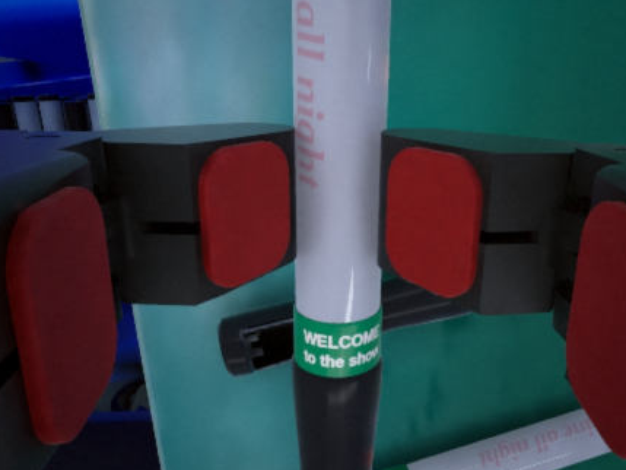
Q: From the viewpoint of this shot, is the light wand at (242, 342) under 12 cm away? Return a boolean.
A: False
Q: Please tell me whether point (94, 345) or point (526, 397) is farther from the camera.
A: point (526, 397)
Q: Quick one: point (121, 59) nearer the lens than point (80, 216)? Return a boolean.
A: False
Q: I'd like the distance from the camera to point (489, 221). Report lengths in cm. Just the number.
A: 11.2
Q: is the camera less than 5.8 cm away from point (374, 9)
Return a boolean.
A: False
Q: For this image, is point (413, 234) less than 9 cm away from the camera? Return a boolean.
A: False
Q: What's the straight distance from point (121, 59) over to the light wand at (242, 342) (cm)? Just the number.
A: 13.7
